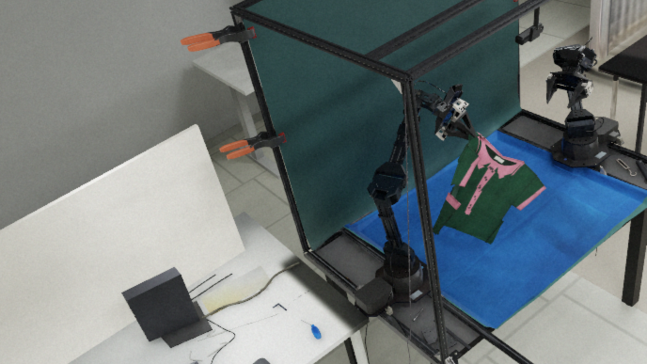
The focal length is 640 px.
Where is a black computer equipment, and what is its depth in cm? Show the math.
Pixel: (165, 300)
Edges: (140, 326), (190, 298)
Span in the image = √((190 - 140)² + (326 - 298)²) = 57 px
Physical span ≈ 20.5 cm
Distance = focal length · physical span / span in the image = 640 · 20.5 / 57 = 230.2 cm
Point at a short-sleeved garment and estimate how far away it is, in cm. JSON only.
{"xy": [488, 185], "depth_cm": 207.5}
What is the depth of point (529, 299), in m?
2.08
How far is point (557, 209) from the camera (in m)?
2.37
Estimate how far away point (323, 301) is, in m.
2.31
